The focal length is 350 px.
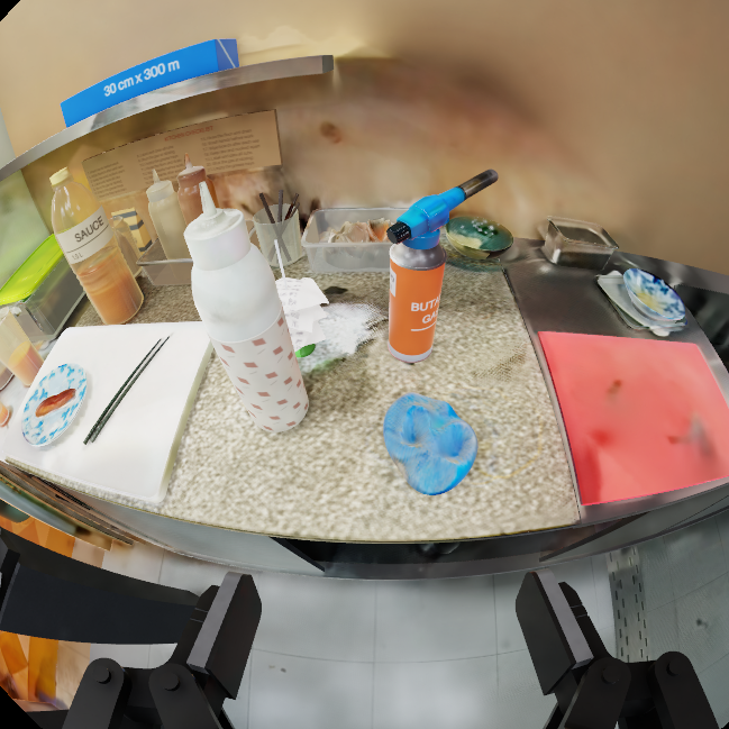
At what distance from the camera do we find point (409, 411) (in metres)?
0.393

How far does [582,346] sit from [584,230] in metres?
0.358

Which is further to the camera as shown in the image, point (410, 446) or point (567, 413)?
point (567, 413)

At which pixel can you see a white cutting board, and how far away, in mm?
(155, 408), 423 mm

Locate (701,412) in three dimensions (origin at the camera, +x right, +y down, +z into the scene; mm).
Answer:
(552, 86, 378)

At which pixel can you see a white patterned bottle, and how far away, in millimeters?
(265, 346), 308 millimeters

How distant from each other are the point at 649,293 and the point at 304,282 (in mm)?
693

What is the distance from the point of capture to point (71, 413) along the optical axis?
0.402 m

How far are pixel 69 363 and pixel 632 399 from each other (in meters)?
0.927

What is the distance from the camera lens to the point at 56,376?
451 millimetres

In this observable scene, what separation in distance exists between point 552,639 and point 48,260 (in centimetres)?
100.0

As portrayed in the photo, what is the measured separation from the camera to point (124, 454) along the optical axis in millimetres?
377

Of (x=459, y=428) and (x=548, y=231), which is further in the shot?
(x=548, y=231)

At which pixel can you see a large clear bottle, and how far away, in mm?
(81, 230), 407 mm

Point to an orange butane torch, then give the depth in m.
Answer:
(424, 290), 0.382 m

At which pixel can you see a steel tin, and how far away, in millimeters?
[563, 239], 577 millimeters

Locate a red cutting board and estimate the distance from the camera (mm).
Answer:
[627, 418], 392 mm

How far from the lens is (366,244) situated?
56.3 centimetres

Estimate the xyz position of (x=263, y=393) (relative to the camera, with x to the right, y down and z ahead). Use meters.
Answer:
(-0.105, 0.030, 0.351)

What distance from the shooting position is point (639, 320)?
52.2 centimetres

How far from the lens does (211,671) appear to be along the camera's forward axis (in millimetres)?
55

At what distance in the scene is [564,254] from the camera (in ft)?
1.986
